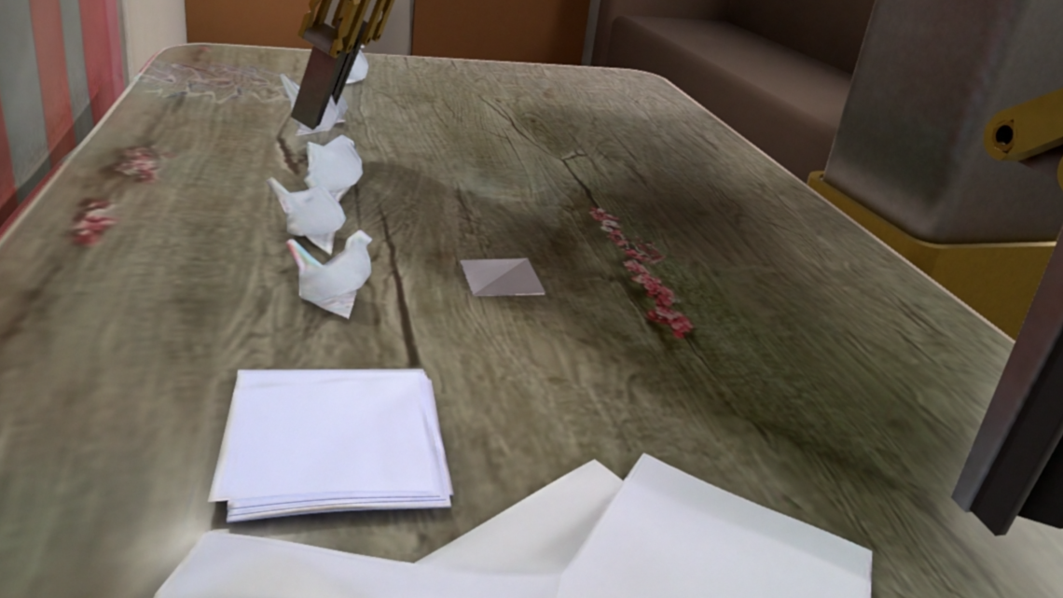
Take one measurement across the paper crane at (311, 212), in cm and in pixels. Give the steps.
Actual size: about 4.9 cm
Opposite edges: (272, 190), (339, 228)
Apparent size = sqrt((339 - 272)^2 + (228 - 190)^2) = 77 px
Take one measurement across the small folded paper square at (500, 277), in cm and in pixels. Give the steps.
Actual size: about 4.4 cm
Opposite edges: (466, 278), (536, 276)
Apparent size = sqrt((536 - 466)^2 + (278 - 276)^2) = 70 px
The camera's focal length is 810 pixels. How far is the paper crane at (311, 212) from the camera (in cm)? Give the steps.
Depth = focal length * actual size / apparent size = 810 * 4.9 / 77 = 51.5 cm
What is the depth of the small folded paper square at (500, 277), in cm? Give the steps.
Depth = focal length * actual size / apparent size = 810 * 4.4 / 70 = 50.9 cm
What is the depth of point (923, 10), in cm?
61.8
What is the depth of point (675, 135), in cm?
79.7
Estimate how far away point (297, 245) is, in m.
0.423
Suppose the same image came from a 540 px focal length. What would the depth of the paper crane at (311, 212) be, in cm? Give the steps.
Depth = focal length * actual size / apparent size = 540 * 4.9 / 77 = 34.4 cm
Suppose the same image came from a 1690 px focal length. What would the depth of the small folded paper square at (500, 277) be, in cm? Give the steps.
Depth = focal length * actual size / apparent size = 1690 * 4.4 / 70 = 106.2 cm
